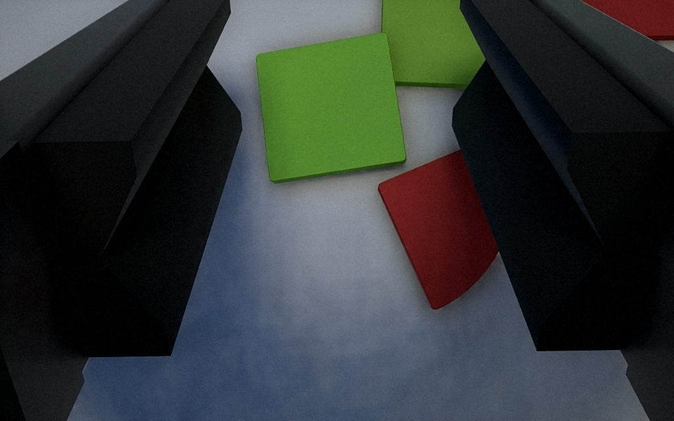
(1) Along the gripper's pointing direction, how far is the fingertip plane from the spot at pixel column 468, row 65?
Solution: Around 1.1 inches.
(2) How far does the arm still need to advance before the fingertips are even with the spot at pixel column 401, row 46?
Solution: Around 1.2 inches.
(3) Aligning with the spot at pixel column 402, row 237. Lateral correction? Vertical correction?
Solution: Right: 0.4 inches and down: 1.4 inches.
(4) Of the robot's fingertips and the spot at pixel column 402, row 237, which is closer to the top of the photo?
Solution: The robot's fingertips.
